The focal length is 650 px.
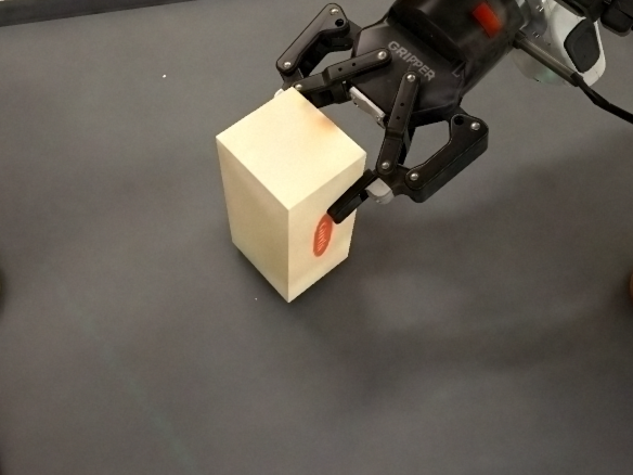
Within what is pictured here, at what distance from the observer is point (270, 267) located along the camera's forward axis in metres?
0.460

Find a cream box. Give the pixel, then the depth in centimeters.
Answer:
[265,205], 38.9 centimeters

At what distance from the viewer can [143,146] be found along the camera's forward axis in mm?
550

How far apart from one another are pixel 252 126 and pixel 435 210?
205mm

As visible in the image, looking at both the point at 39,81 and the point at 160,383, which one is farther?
the point at 39,81

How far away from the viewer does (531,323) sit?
0.495 meters

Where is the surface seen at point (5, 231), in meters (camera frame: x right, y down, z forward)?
(-0.249, -0.005, 0.504)

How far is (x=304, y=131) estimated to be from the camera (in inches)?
15.29

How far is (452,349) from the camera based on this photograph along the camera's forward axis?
0.481 metres

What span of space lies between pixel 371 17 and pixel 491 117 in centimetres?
15.6

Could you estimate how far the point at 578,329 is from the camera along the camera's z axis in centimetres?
49.6

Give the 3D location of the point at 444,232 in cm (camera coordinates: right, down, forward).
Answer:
(10.2, -0.4, 52.8)

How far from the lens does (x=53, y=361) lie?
18.03 inches

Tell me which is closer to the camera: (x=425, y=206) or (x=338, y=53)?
(x=425, y=206)

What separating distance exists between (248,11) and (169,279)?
29.3 cm

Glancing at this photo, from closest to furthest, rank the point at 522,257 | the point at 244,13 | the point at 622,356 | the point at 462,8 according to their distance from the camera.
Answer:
the point at 462,8 < the point at 622,356 < the point at 522,257 < the point at 244,13

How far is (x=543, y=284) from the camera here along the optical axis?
51.1 cm

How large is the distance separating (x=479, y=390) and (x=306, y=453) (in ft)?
0.428
